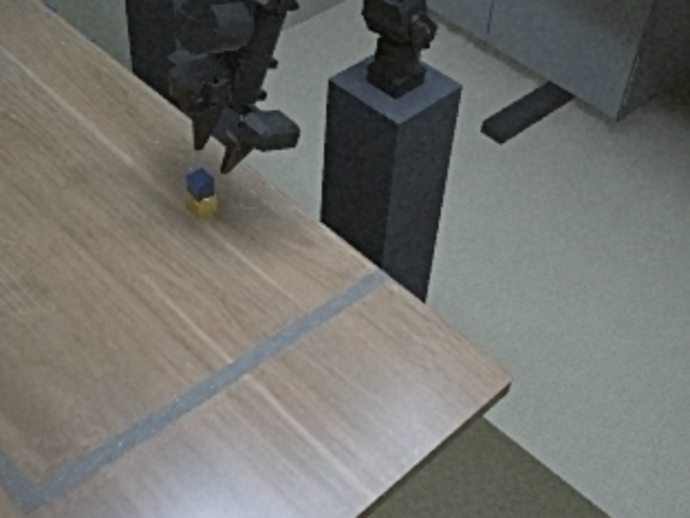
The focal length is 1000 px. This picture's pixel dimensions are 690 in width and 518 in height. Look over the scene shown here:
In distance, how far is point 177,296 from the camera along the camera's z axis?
1.143 metres

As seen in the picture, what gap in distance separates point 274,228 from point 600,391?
1.028m

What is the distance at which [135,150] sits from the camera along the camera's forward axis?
1.310 metres

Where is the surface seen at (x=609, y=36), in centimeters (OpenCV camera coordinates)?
(65.7, -55.3, 243.6)

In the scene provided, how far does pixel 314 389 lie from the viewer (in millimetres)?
1066

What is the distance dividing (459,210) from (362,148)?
911 millimetres

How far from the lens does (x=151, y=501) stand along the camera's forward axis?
96.7 cm

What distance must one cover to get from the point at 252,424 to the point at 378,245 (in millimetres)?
589

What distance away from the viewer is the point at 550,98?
8.591 feet

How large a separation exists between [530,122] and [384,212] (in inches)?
46.15

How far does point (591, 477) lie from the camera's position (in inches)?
73.61

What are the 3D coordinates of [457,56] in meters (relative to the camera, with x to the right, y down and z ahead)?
(0.318, -0.572, 2.787)

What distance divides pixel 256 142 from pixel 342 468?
35.6 centimetres

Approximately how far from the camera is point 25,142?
1.310m

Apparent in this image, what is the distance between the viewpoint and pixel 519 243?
7.492 feet

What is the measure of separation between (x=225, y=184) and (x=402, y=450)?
0.438 m

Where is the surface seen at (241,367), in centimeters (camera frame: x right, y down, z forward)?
(-10.9, 11.3, 108.0)

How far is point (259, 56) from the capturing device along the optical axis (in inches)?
43.20
